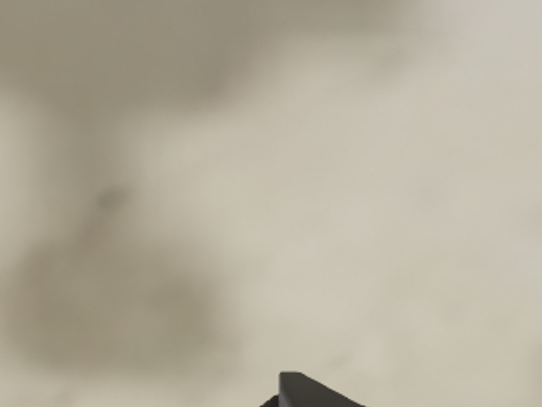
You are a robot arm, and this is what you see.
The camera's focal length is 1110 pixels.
Input: Can you measure the spot at (462, 241) to the spot at (196, 305)? Answer in centimeters. Digits only.
Output: 5.5
Input: what depth is the spot at (196, 305) at
Answer in centimeters. Digits only.
Output: 22.7
Input: depth from camera for the spot at (150, 22)
Answer in centimeters. Digits only.
Output: 19.7
Input: Say whether the spot at (142, 14) is located less than 45 centimeters from the camera that shot this.
Output: yes
